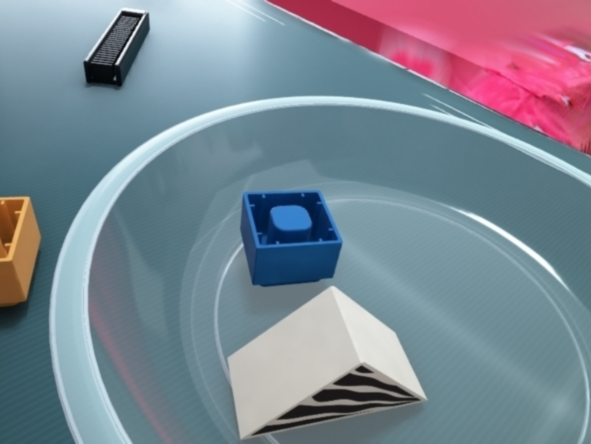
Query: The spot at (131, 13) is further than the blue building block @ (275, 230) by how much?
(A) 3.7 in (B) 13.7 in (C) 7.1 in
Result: C
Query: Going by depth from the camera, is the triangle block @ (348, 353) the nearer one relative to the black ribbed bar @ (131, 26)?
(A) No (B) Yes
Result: B
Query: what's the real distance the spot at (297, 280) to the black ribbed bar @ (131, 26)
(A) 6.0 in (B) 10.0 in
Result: B
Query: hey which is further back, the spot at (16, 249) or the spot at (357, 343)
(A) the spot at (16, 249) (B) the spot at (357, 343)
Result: A
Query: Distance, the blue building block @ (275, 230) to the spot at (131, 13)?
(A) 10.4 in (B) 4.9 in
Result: A
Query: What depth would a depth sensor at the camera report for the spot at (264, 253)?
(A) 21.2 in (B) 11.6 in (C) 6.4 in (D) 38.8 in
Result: C
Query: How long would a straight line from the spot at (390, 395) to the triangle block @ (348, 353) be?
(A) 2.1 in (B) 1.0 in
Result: B
